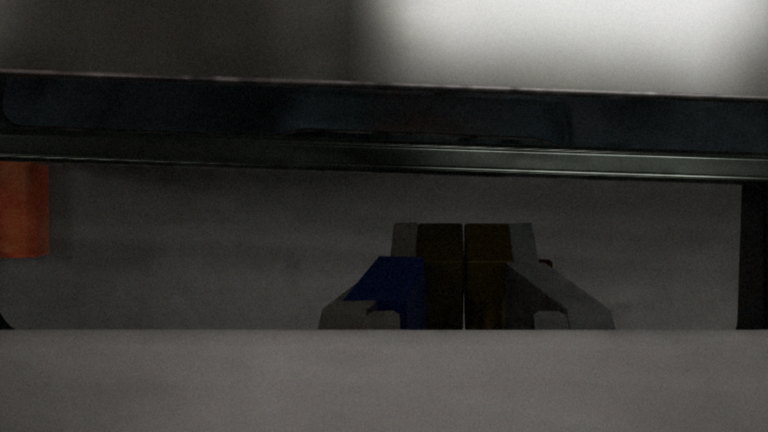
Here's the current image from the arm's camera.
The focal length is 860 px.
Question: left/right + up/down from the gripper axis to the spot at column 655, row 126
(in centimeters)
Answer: 6.6 to the right / 2.0 down

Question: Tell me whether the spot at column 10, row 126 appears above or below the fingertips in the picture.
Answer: above

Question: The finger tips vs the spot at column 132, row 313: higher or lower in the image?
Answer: higher

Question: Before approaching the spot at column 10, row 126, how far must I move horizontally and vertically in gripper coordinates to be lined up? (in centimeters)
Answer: 16.0 to the left / 2.9 down

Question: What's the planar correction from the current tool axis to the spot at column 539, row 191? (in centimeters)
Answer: 3.8 to the right / 8.4 down

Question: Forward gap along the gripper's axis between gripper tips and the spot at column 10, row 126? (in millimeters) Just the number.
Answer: 123

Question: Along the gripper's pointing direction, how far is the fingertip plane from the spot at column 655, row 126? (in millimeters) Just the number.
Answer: 104

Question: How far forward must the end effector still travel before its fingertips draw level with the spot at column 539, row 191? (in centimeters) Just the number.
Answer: 17.4

